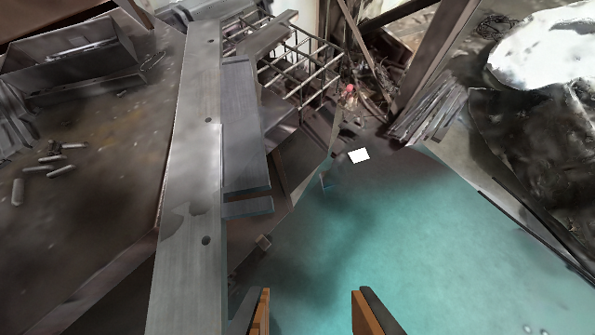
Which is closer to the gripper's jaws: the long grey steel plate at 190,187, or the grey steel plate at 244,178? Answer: Between the long grey steel plate at 190,187 and the grey steel plate at 244,178, the end effector is closest to the grey steel plate.
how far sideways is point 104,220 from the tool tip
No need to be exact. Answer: Lining my fingers up with point 104,220 takes a sideways move of 24 centimetres left.
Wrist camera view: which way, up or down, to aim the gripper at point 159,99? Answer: To point straight at point 159,99, the robot's hand shifts in its camera picture up.
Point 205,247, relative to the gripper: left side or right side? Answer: To center on point 205,247, the arm must translate left.
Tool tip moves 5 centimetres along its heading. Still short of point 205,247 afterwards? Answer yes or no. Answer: yes
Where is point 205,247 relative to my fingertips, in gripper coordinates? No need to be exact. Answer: In the end effector's own frame, reaching point 205,247 takes a move of 10 centimetres left, 2 centimetres down and 12 centimetres forward.
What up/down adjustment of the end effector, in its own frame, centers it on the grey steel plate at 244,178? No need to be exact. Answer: In the gripper frame, the vertical correction needed to align with the grey steel plate at 244,178 is 5 centimetres up.
